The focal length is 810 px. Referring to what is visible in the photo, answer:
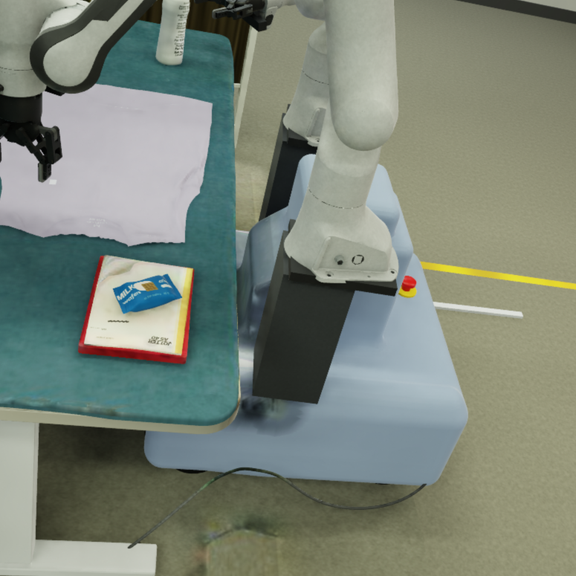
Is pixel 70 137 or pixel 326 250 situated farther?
pixel 70 137

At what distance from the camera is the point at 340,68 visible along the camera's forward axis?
1.260 metres

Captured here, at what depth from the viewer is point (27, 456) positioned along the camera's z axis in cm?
148.1

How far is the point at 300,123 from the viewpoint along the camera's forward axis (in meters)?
1.879

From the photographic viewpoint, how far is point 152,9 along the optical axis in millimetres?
2765

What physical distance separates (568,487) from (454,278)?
877 millimetres

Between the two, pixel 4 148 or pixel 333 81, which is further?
pixel 4 148

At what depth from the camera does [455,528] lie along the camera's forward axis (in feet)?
6.589

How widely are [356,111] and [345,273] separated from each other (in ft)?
1.182

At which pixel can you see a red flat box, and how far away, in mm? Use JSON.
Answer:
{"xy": [117, 352], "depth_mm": 1252}

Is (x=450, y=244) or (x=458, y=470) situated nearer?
(x=458, y=470)

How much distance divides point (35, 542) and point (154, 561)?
0.820ft

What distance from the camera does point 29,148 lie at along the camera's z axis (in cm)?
135.7

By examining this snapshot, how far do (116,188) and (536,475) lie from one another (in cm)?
136.7

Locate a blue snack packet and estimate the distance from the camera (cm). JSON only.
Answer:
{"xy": [127, 299], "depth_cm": 130.2}

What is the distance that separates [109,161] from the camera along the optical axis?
1.664m

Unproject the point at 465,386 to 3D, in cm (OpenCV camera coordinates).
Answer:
(52.9, 29.2, 241.3)

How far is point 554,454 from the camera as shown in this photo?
227.0 cm

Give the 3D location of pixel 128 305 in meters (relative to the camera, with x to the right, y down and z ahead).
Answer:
(-0.252, 0.027, 1.296)
